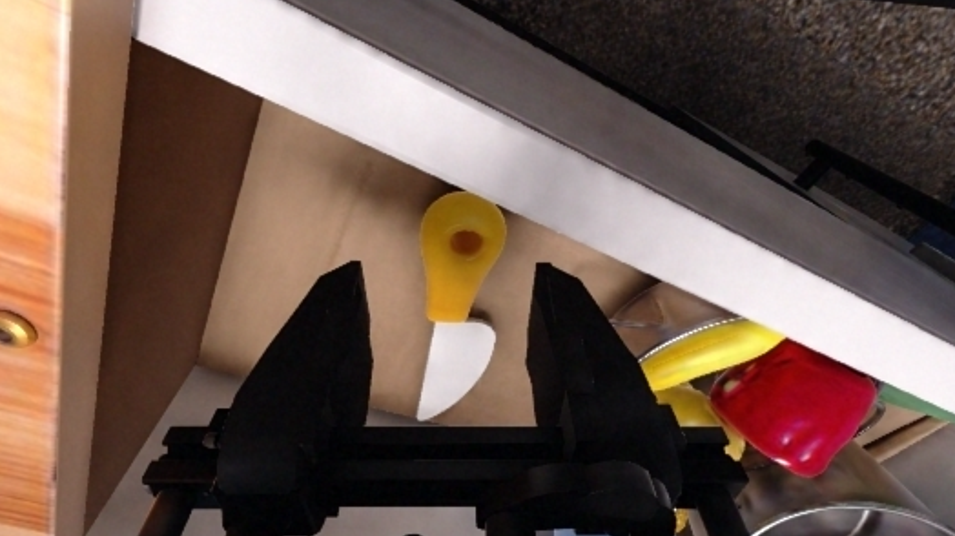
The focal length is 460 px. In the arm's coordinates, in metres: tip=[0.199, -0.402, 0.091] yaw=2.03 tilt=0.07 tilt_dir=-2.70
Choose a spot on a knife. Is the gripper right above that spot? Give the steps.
Knife: at (472, 247)
Where the gripper would land: (450, 238)
Offset right in the picture ~ 0.007 m
Offset up in the picture ~ -0.004 m
Picture right, in the arm's axes = (cos(yaw), sin(yaw)) = (cos(2.03), sin(2.03)) = (-0.443, 0.896)
Picture up, in the arm's axes = (-sin(yaw), cos(yaw)) = (-0.896, -0.443)
Move = offset right * picture right + offset up * picture up = 0.007 * (-0.443, 0.896) + (-0.004) * (-0.896, -0.443) = (0.000, 0.008) m
Target = tip + move = (0.199, -0.402) + (0.000, 0.008) = (0.199, -0.394) m
Length of the move = sqrt(0.000**2 + 0.008**2) = 0.008 m
Lined up (within 0.02 m)? 0.008 < 0.02, so yes
